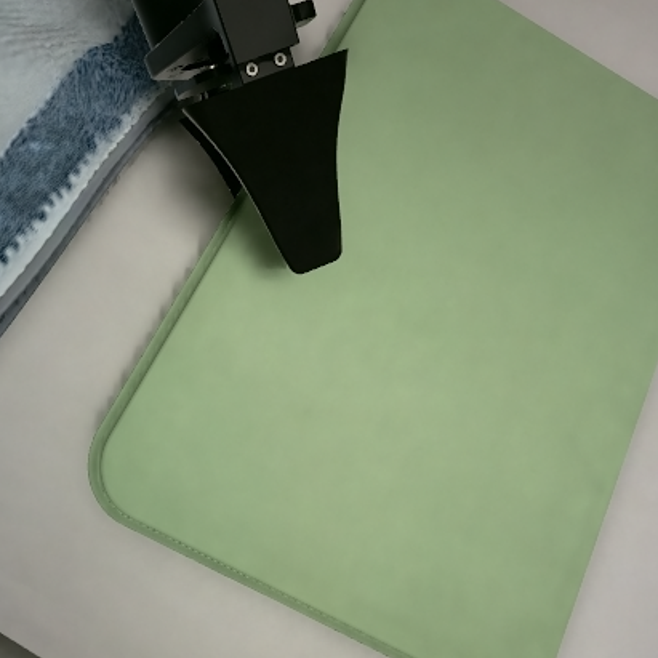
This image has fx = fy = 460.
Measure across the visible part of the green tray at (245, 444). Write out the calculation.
Actual span ≈ 35.7 cm
Edge pixels: (294, 609), (575, 48)
Apparent span = √((575 − 294)² + (609 − 48)²) = 627 px
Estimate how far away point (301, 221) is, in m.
0.174
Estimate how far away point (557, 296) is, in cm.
26.3
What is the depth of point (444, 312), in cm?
25.0
